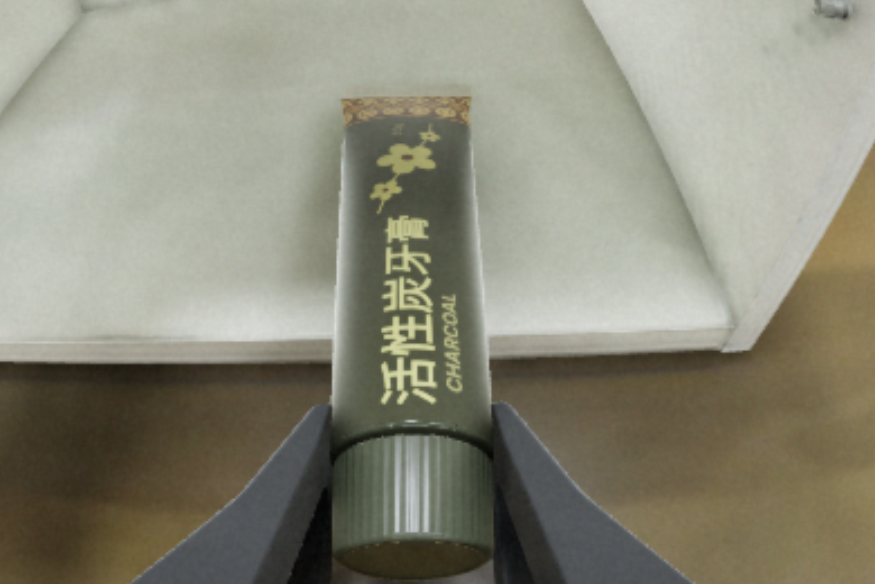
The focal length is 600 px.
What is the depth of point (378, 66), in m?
0.241
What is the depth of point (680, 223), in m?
0.178
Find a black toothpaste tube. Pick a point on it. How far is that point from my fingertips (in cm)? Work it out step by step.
Where the fingertips would meet: pixel (411, 428), depth ≈ 11.0 cm
Black toothpaste tube: pixel (389, 270), depth ≈ 11.7 cm
Forward = object depth - fingertip depth = 11.7 - 11.0 = 0.7 cm
Right of the fingertips ≈ -0.4 cm
Down from the fingertips ≈ -2.9 cm
Straight-line distance = √(forward² + right² + down²) = √(0.7² + (-0.4)² + (-2.9)²) = 3.0 cm
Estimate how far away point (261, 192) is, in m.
0.196
